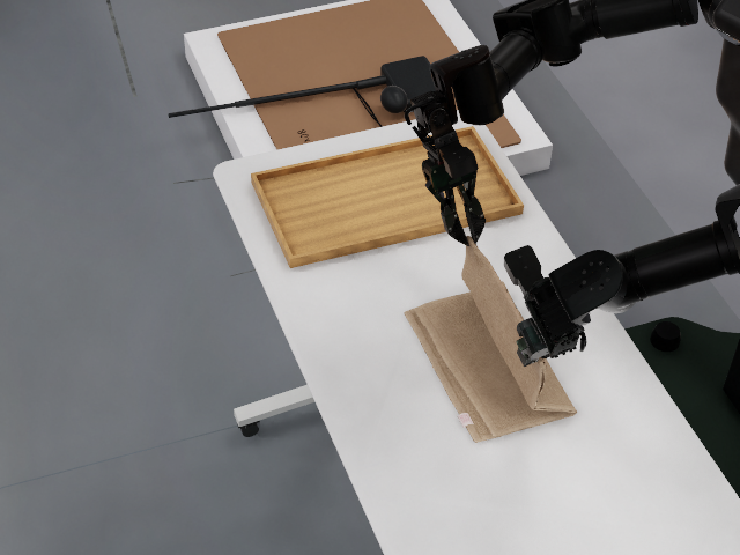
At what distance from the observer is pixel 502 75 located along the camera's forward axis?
236.6 cm

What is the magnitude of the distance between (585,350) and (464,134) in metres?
0.623

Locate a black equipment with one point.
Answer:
(408, 79)

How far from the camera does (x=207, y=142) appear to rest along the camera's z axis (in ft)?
13.421

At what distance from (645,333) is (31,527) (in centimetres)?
148.2

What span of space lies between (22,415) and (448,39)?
1.798 metres

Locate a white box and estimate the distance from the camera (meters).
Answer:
[205, 65], 4.194 meters

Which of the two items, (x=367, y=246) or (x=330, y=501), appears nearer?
(x=367, y=246)

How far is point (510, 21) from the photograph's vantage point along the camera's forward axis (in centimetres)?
247.7

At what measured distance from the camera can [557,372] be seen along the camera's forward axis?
2469 millimetres

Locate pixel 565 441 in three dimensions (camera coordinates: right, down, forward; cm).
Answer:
(33.7, 28.1, 236.2)

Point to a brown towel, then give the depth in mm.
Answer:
[458,352], 2487 mm

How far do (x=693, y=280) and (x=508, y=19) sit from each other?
74.3cm

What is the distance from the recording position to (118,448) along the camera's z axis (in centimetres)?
330.7

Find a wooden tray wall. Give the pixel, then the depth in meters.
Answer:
[387,238], 2.671 meters

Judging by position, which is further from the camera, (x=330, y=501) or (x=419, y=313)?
(x=330, y=501)

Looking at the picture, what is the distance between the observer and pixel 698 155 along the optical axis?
13.452ft

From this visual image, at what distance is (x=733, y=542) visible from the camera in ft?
7.305

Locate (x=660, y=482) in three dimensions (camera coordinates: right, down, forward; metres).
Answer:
(0.488, 0.345, 2.306)

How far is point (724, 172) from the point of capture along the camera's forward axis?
4.048 metres
